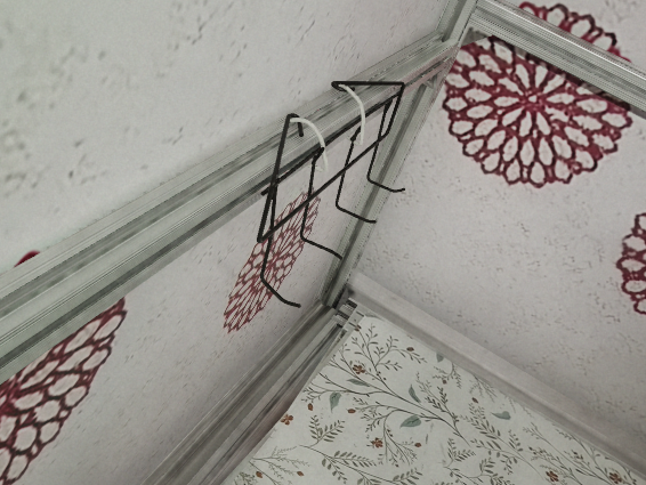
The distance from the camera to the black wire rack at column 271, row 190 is 17.5 inches.
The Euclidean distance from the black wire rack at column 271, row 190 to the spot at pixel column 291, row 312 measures 19.7 inches.
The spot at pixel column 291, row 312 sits 36.5 inches from the camera.
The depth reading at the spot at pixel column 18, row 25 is 9.8 inches.
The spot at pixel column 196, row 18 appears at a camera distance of 13.8 inches.
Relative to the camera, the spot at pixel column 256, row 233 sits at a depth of 24.9 inches.
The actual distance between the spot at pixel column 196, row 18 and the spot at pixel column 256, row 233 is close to 11.8 inches.
